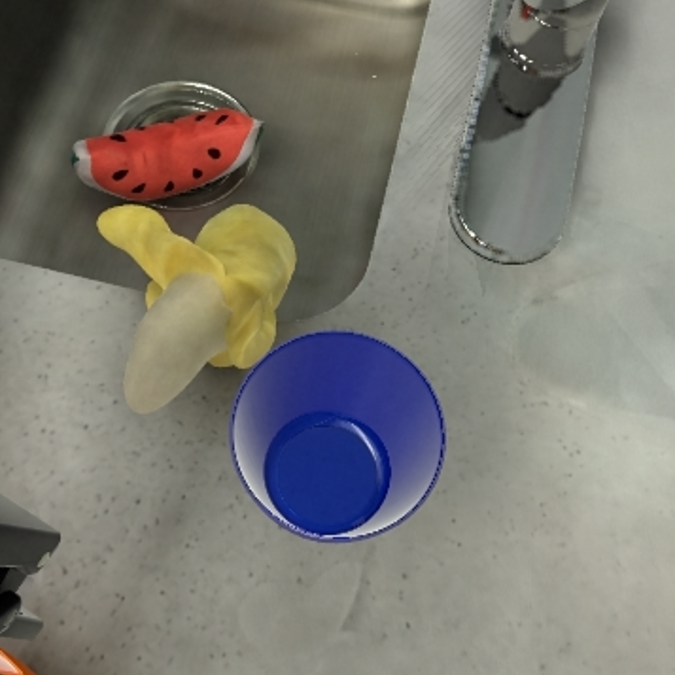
the watermelon slice toy at (159,171) actual length	12.5 cm.
the watermelon slice toy at (159,171) real width	4.9 cm.
camera-nearest of the blue cup at (333,415) and the faucet at (539,104)	The blue cup.
width (the blue cup at (333,415))	7.8 cm.
range to the banana at (248,250)	34.4 cm.
